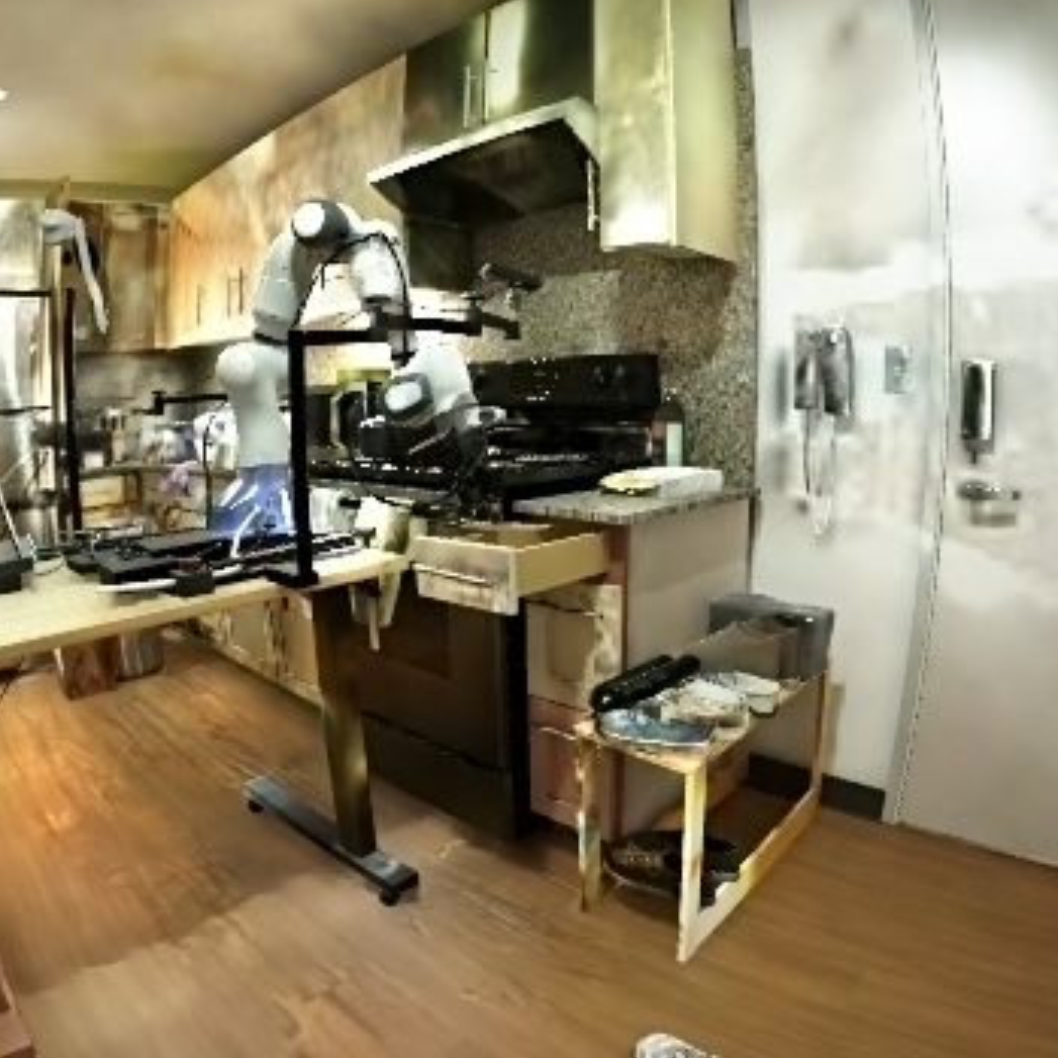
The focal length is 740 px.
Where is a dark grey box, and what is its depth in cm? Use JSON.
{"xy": [810, 632], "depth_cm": 160.1}
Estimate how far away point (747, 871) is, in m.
1.53
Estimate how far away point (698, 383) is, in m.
1.90
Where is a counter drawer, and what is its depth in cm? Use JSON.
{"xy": [465, 574], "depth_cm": 129.0}
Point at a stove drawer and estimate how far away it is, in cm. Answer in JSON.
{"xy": [395, 765], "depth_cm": 193.7}
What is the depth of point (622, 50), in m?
1.48
